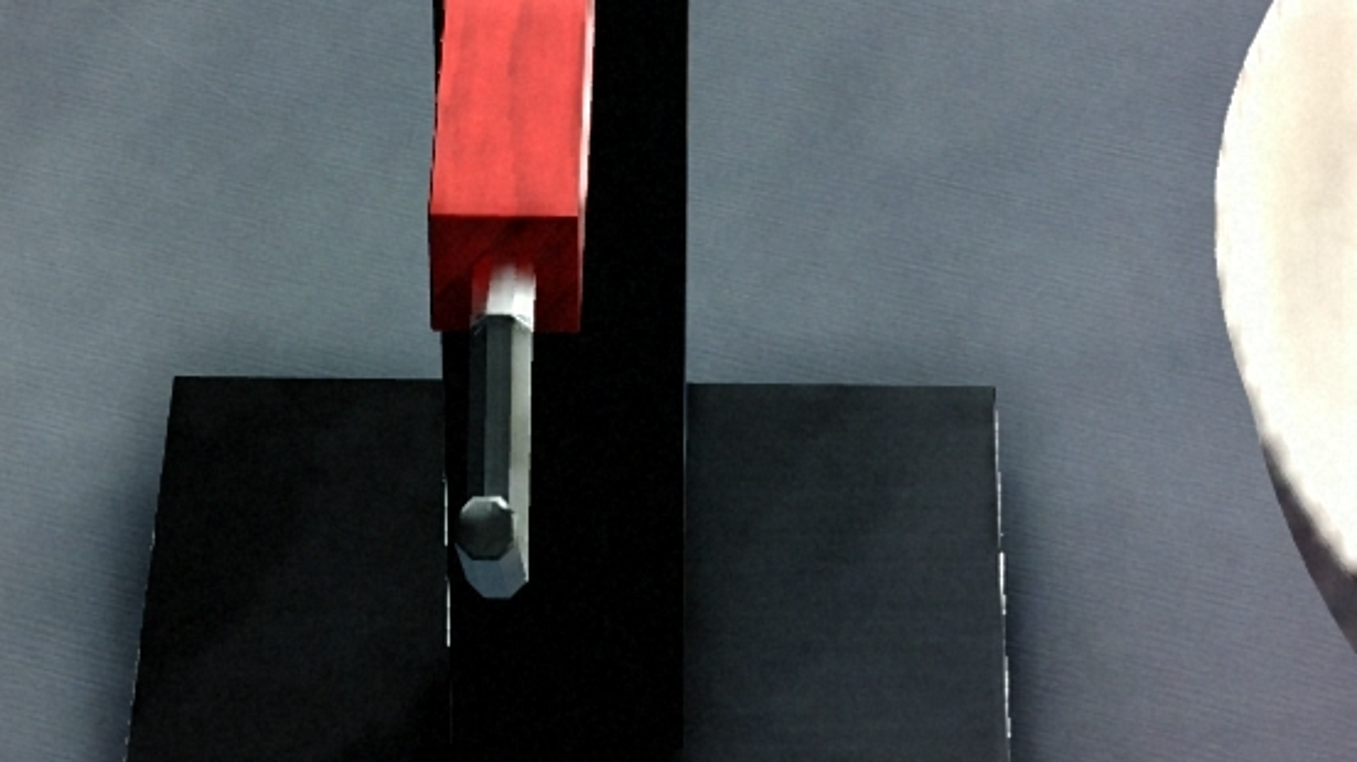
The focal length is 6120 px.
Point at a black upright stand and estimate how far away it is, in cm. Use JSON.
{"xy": [483, 583], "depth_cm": 39.3}
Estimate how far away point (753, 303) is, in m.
0.655
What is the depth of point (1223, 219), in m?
0.481
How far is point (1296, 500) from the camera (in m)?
0.457
